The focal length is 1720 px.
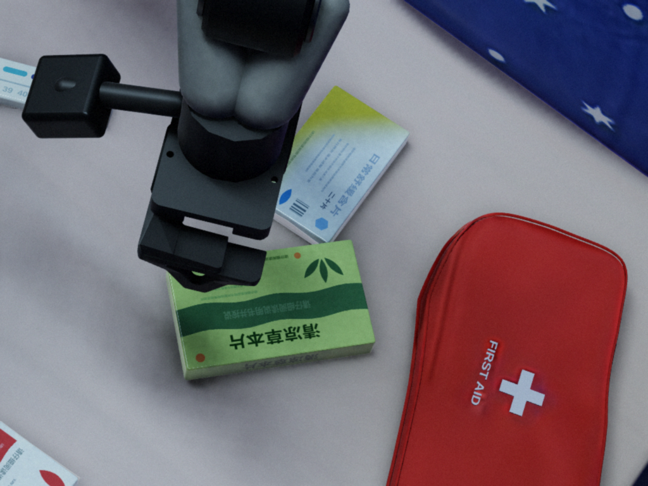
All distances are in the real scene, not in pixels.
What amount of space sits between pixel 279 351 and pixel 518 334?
0.156 m

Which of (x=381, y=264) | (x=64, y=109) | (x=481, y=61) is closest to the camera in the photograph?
(x=64, y=109)

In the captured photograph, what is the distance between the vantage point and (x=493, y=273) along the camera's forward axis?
3.710ft

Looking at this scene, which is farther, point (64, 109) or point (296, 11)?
point (64, 109)

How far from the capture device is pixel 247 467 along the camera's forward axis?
1.085m

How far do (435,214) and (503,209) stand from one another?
0.160 ft

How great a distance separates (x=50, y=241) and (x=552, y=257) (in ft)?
1.088

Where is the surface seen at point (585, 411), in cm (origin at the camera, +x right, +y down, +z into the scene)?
(16.7, 10.8, 109.8)

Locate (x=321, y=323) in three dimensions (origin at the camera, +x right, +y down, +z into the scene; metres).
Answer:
(-0.002, 0.052, 1.112)

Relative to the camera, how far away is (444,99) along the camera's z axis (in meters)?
1.221

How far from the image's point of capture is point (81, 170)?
1158mm

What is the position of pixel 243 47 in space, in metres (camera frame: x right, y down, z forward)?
(-0.040, -0.098, 0.861)

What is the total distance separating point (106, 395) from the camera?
109.3 cm

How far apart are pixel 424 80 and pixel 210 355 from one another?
27.1 cm

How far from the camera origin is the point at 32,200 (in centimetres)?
114.3

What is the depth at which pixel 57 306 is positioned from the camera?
1114mm

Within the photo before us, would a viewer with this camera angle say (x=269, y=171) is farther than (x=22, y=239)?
No

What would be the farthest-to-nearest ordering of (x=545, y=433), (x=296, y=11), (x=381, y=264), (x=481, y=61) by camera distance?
1. (x=481, y=61)
2. (x=381, y=264)
3. (x=545, y=433)
4. (x=296, y=11)

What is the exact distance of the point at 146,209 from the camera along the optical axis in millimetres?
1152

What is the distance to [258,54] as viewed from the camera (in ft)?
2.814

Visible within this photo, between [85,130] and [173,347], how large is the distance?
0.803 feet

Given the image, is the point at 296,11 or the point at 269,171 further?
the point at 269,171

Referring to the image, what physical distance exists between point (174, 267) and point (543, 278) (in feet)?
0.960
